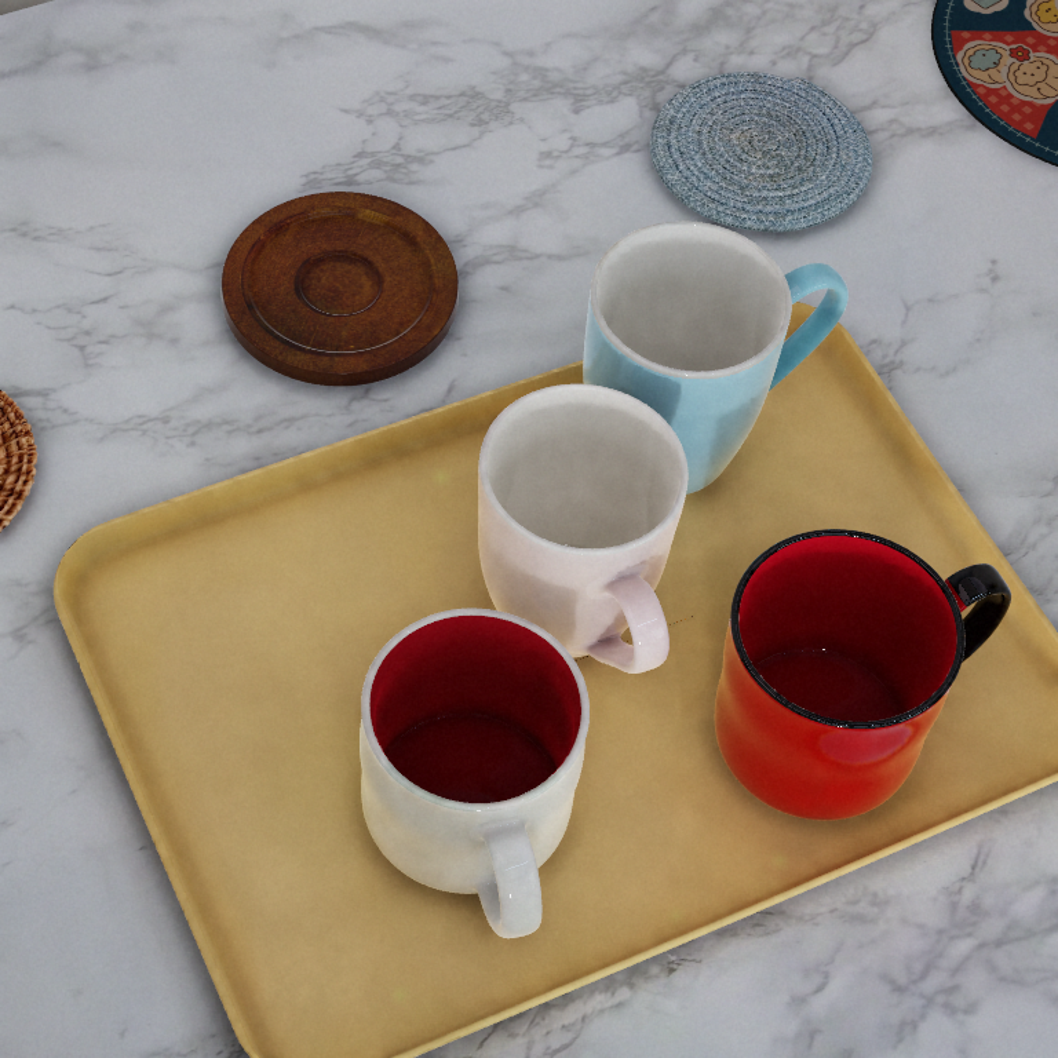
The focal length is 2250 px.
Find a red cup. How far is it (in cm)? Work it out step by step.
Location: (847, 693)
Opposite edges: (753, 795), (902, 547)
Apparent span = √((902 - 753)² + (795 - 547)²) = 289 px
True span ≈ 11.5 cm
Distance from the camera = focal length × true span / apparent span = 2250 × 11.5 / 289 = 89.5 cm
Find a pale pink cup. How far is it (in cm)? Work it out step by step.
Location: (551, 473)
Opposite edges: (478, 514), (673, 536)
Apparent span = √((673 - 478)² + (536 - 514)²) = 196 px
True span ≈ 7.6 cm
Distance from the camera = focal length × true span / apparent span = 2250 × 7.6 / 196 = 87.2 cm
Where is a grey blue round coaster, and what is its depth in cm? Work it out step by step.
Location: (799, 153)
Opposite edges: (650, 138), (871, 165)
Apparent span = √((871 - 650)² + (165 - 138)²) = 223 px
True span ≈ 11.0 cm
Distance from the camera = focal length × true span / apparent span = 2250 × 11.0 / 223 = 111.0 cm
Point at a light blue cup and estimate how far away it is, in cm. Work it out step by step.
Location: (718, 289)
Opposite edges: (600, 257), (771, 389)
Apparent span = √((771 - 600)² + (389 - 257)²) = 216 px
True span ≈ 8.9 cm
Distance from the camera = focal length × true span / apparent span = 2250 × 8.9 / 216 = 92.7 cm
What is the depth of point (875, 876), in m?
0.90
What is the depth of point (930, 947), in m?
0.89
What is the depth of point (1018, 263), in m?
1.09
